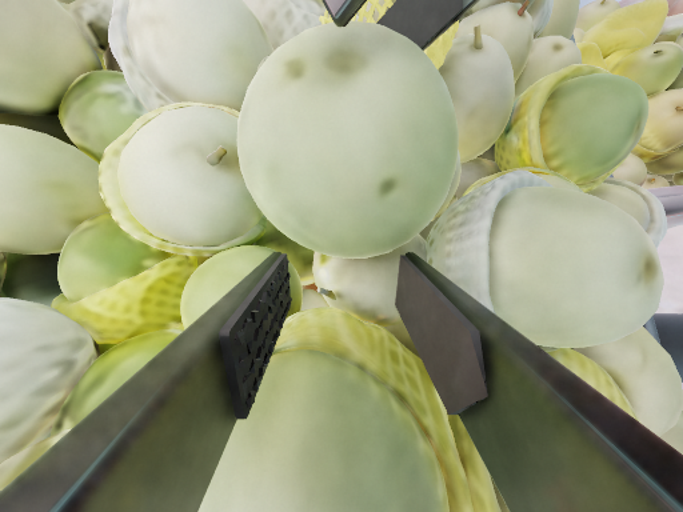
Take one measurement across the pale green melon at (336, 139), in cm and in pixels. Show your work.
Actual size ≈ 7.7 cm
Endpoints: (237, 139), (458, 139)
Size in pixels = 458 - 237 = 221 px
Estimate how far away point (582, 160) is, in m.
0.16
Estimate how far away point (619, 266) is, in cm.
7.3
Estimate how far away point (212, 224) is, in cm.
11.9
